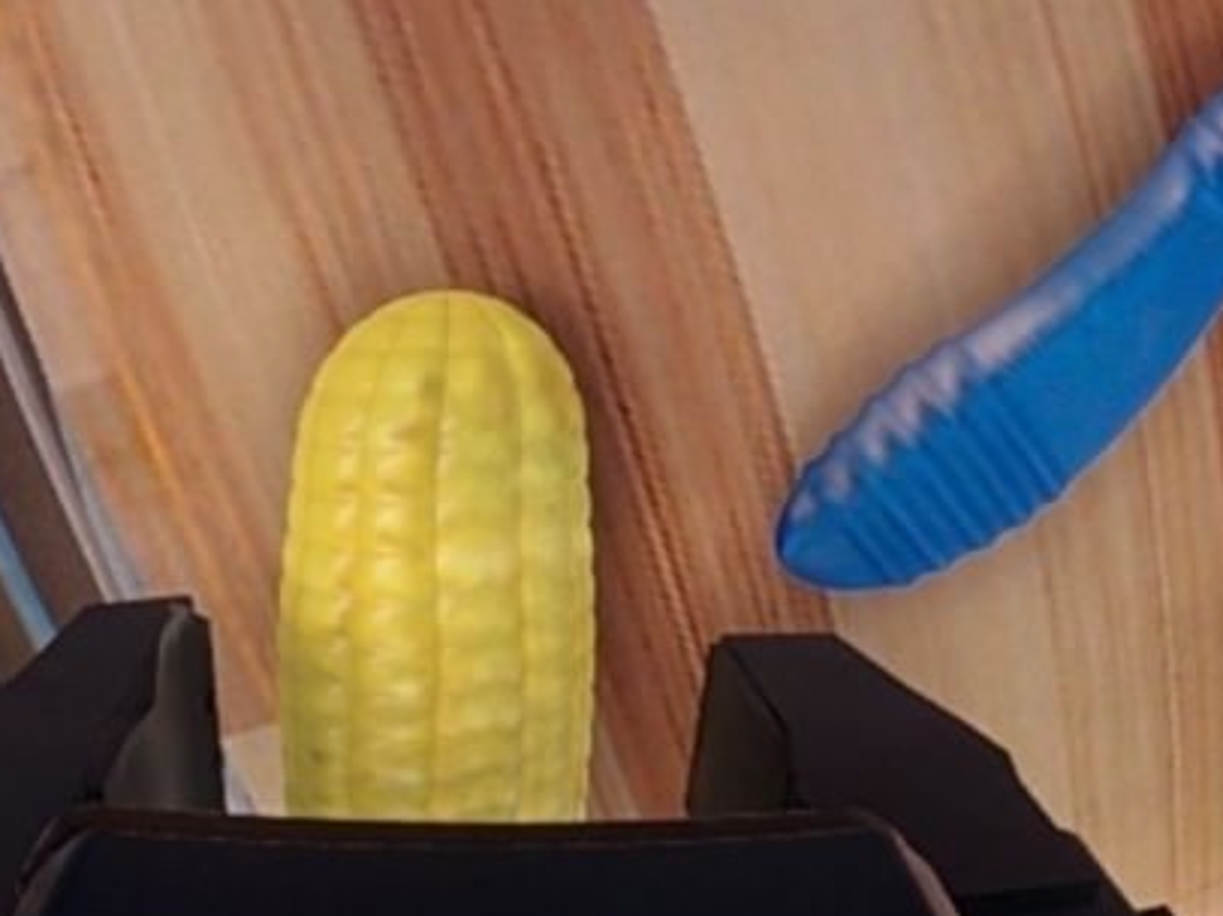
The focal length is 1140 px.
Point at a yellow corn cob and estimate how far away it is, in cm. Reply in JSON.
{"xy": [468, 546], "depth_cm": 9.7}
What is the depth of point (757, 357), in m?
0.123
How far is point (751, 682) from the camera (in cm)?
8.7
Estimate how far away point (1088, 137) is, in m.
0.118
